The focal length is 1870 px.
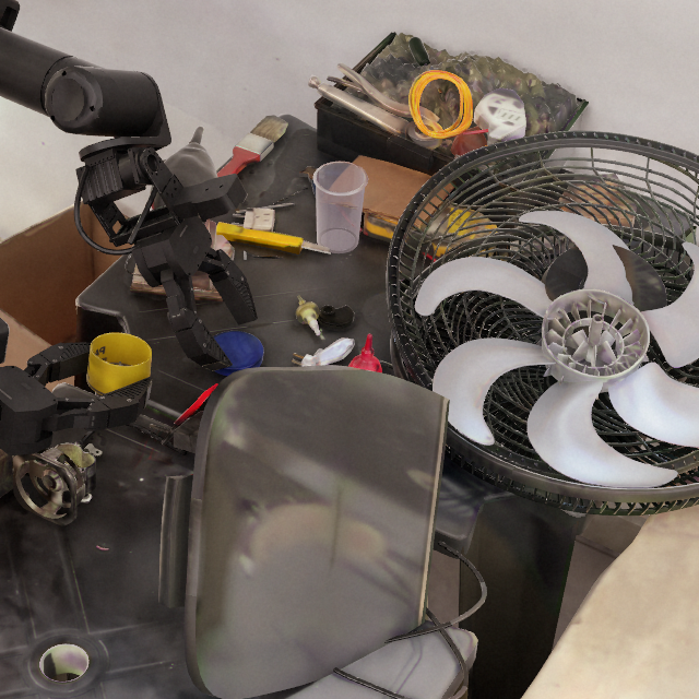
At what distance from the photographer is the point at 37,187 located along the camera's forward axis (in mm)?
3226

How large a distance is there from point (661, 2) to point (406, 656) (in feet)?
3.136

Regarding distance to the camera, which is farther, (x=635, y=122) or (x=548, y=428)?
(x=635, y=122)

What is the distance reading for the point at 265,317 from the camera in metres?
2.272

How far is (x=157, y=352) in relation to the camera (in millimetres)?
2217

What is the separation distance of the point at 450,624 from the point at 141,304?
61.2 cm

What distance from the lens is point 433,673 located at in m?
1.871

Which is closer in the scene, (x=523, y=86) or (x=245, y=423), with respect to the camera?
(x=245, y=423)

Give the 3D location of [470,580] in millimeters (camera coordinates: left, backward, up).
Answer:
(-135, -2089, -258)

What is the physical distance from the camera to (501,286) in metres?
2.152

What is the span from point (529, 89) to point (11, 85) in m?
0.733

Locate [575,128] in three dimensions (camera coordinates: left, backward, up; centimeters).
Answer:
(-30.4, -252.1, 29.8)

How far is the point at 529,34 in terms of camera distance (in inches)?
98.67

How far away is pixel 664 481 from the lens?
199.9 centimetres

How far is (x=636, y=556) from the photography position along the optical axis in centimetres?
200.6

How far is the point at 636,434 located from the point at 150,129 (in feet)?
2.155

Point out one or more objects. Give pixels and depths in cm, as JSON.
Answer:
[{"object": "black fan grille", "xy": [638, 270], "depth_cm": 220.0}, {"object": "fan blades", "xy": [676, 409], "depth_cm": 206.7}, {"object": "clear plastic cup", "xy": [339, 226], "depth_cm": 233.9}]

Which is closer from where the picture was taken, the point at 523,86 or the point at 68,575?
the point at 68,575
